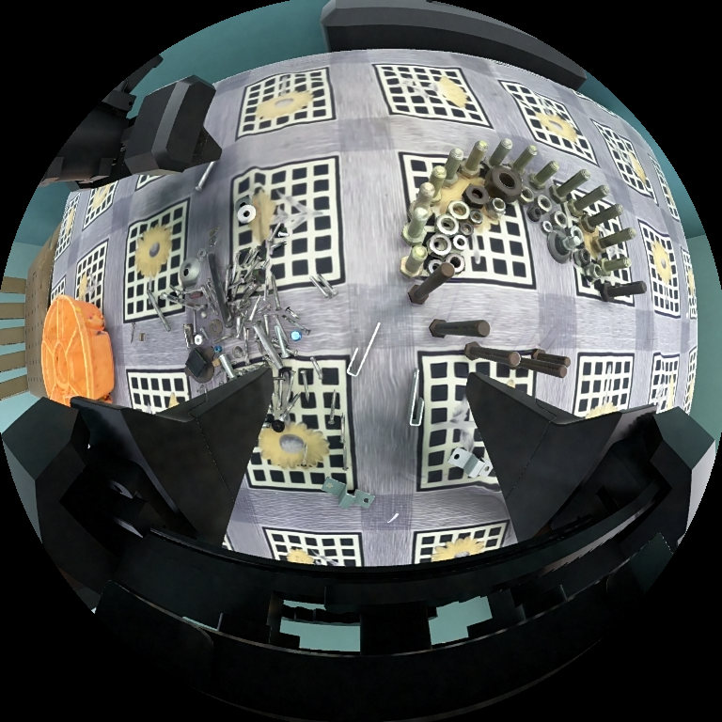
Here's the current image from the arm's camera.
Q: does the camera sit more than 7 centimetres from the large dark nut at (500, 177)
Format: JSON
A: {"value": true}
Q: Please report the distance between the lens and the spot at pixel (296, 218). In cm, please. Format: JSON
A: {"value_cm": 19.3}
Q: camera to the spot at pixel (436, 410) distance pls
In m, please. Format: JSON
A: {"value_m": 0.204}
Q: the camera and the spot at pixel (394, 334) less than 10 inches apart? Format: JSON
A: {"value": true}
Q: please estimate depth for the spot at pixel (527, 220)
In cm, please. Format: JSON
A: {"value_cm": 17.7}
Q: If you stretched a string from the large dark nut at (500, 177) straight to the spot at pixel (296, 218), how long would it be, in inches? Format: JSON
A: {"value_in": 7.5}
